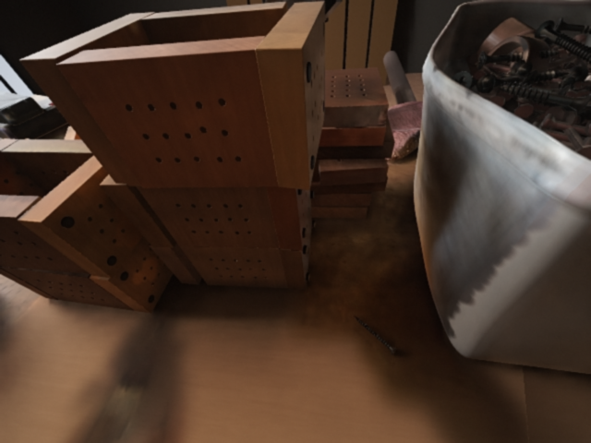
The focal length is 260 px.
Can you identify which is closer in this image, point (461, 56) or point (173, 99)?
point (173, 99)

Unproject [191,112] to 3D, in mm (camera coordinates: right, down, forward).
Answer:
(-48, -51, 119)

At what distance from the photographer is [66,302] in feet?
0.877

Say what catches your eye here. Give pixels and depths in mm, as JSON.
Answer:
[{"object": "brown pipe fitting", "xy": [525, 41], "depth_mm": 162}]

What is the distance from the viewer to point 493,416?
179 millimetres

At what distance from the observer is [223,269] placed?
0.237 m

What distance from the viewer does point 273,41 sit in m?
0.102

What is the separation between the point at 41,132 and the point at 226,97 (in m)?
0.646

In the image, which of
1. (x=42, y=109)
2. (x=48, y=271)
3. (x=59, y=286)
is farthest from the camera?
(x=42, y=109)

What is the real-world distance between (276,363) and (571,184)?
0.695 feet

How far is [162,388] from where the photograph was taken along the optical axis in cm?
20.8

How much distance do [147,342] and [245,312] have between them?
0.298 ft

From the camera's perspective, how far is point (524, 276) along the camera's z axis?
120 mm

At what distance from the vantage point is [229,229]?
0.191 metres

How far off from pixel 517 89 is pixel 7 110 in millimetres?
727

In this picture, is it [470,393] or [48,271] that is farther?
[48,271]

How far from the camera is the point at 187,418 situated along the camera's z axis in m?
0.193

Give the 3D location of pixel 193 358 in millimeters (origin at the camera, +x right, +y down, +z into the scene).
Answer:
(-88, 118, 220)
